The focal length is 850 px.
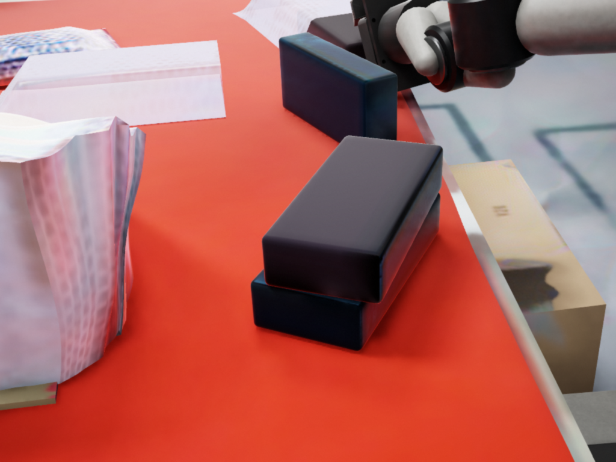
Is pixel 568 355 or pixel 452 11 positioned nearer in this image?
pixel 452 11

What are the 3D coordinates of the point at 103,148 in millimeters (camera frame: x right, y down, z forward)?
(-107, -43, 445)

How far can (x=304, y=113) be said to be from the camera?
2.643 feet

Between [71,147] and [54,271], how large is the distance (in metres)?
0.064

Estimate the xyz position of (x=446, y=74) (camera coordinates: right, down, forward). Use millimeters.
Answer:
(116, -131, 715)

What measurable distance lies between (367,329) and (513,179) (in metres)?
1.313

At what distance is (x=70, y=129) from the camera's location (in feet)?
1.485

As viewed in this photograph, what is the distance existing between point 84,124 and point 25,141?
34mm

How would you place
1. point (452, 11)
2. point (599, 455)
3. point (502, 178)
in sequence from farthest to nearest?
point (502, 178), point (599, 455), point (452, 11)

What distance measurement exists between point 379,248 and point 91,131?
16.5 cm

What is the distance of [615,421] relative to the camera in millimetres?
1237

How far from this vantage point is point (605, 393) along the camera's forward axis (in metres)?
1.294

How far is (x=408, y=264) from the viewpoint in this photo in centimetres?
55.5

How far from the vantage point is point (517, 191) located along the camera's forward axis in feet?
5.571

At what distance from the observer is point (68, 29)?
1.022 meters

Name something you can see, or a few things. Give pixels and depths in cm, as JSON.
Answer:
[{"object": "dark rectangular block", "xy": [360, 100], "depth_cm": 70.6}]

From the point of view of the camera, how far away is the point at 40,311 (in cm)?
44.3

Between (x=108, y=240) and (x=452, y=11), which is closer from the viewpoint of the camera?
(x=108, y=240)
